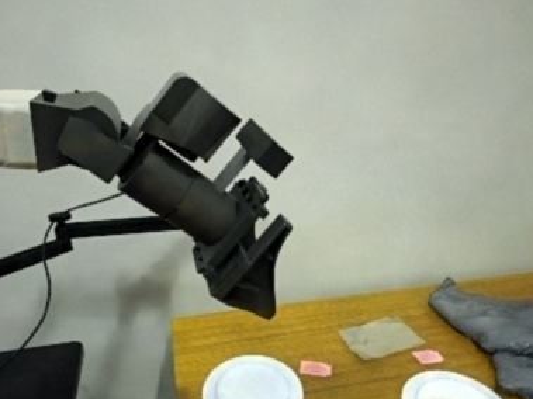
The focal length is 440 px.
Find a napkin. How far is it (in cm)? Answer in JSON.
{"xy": [357, 340], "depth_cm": 95.5}
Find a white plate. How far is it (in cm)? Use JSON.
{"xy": [239, 398], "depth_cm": 80.5}
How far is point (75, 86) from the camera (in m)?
0.821
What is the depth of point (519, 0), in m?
0.921
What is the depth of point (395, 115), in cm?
97.0
